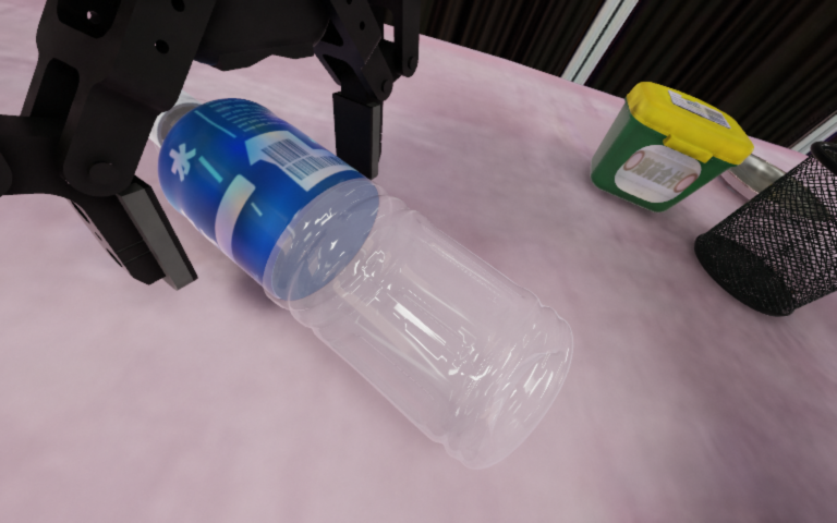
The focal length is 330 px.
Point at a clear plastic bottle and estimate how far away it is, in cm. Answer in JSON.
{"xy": [398, 279], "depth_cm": 10.5}
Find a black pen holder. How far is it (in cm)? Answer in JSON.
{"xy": [734, 260], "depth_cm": 27.7}
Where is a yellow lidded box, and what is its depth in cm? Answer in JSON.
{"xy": [631, 170], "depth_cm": 26.9}
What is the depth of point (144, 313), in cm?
13.3
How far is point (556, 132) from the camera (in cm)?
35.0
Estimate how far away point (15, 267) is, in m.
0.13
